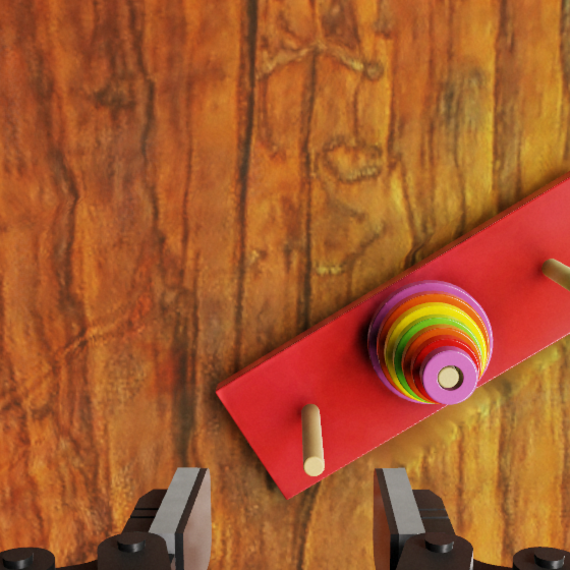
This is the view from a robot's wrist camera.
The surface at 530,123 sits 38.4 centimetres from the camera.
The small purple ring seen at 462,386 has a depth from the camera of 33.0 centimetres.
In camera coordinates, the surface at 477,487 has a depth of 41.2 centimetres.
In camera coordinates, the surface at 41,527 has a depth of 42.0 centimetres.
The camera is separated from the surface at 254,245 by 39.5 centimetres.
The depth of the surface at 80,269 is 39.9 centimetres.
